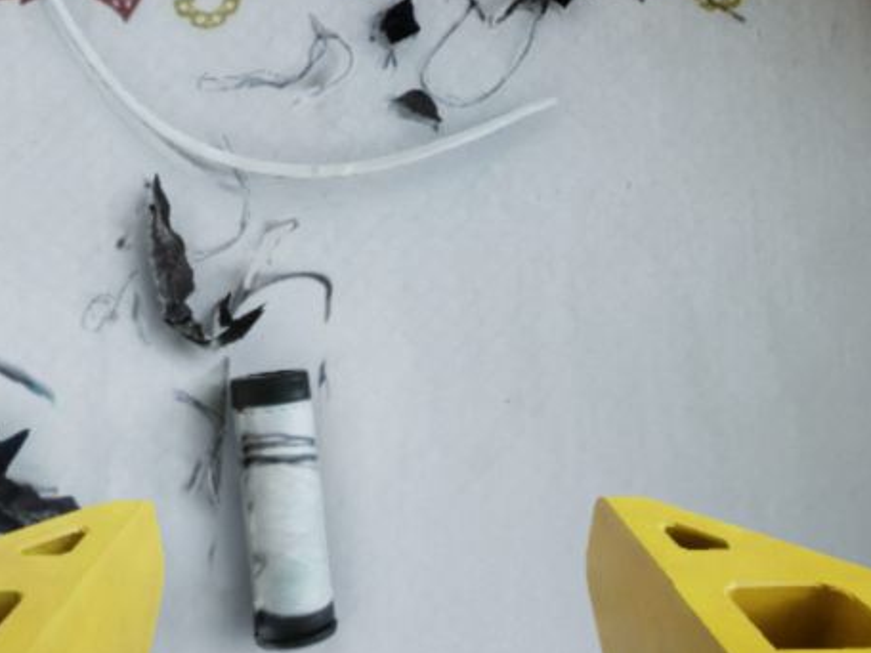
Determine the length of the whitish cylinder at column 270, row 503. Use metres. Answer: Approx. 0.061 m.
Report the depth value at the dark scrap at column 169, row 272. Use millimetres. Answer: Approx. 187 mm.
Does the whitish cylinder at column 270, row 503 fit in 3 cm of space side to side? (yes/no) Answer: Yes.
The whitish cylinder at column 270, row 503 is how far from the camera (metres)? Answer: Approx. 0.174 m.
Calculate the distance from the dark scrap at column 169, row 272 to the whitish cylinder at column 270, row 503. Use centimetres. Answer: Approx. 5.9 cm.
